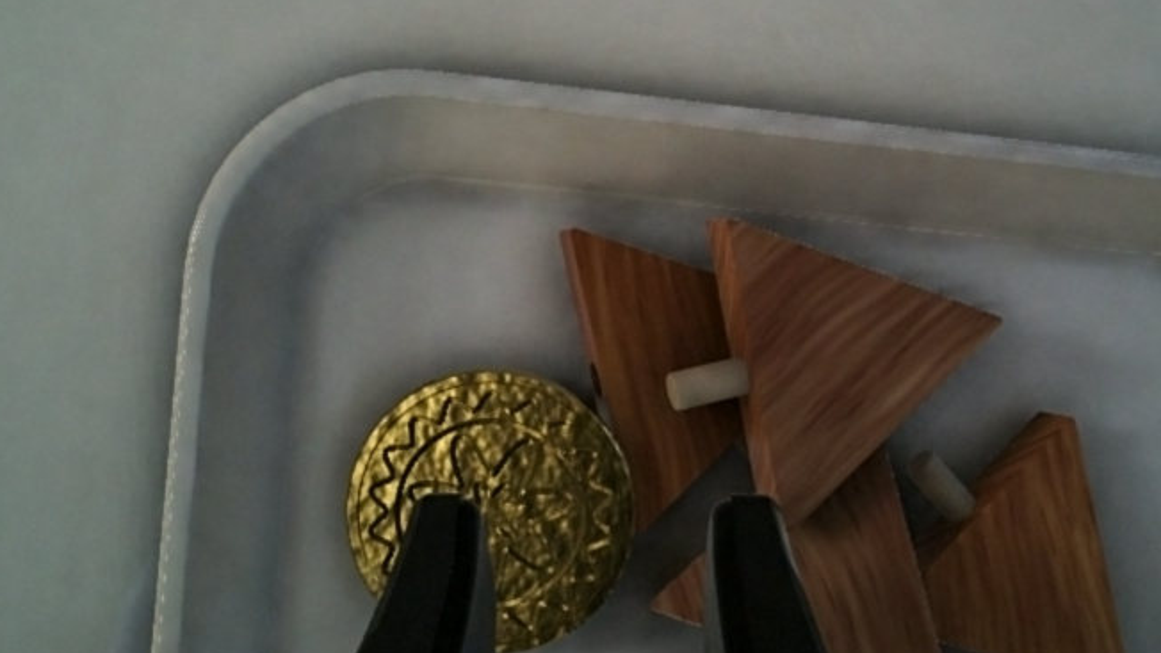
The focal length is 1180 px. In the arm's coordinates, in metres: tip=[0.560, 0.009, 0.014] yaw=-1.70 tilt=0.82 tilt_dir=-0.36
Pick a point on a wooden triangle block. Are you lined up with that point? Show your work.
Wooden triangle block: pixel (983, 593)
Spot straight below the gripper: (533, 480)
Gap right in the image ≈ 0.068 m
Gap up in the image ≈ -0.019 m
Image right, in the arm's axes = (cos(yaw), sin(yaw)) = (cos(-1.70), sin(-1.70)) = (-0.129, -0.992)
Image up, in the arm's axes = (-sin(yaw), cos(yaw)) = (0.992, -0.129)
Move = gap right × image right + gap up × image up = 0.068 × (-0.129, -0.992) + (-0.019) × (0.992, -0.129) = (-0.028, -0.065) m
New position = tip + move = (0.560, 0.009) + (-0.028, -0.065) = (0.532, -0.056) m
Distance to move = √((-0.028)² + (-0.065)²) = 0.071 m
Lined up (within 0.02 m)? 0.071 ≥ 0.02, so no
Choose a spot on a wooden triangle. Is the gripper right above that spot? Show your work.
Wooden triangle: pixel (823, 328)
Spot straight below the gripper: (533, 480)
Gap right in the image ≈ 0.039 m
Gap up in the image ≈ 0.021 m
Image right, in the arm's axes = (cos(yaw), sin(yaw)) = (cos(-1.70), sin(-1.70)) = (-0.129, -0.992)
Image up, in the arm's axes = (-sin(yaw), cos(yaw)) = (0.992, -0.129)
Move = gap right × image right + gap up × image up = 0.039 × (-0.129, -0.992) + 0.021 × (0.992, -0.129) = (0.016, -0.041) m
New position = tip + move = (0.560, 0.009) + (0.016, -0.041) = (0.576, -0.032) m
Distance to move = √(0.016² + (-0.041)²) = 0.044 m
Lined up (within 0.02 m)? 0.044 ≥ 0.02, so no
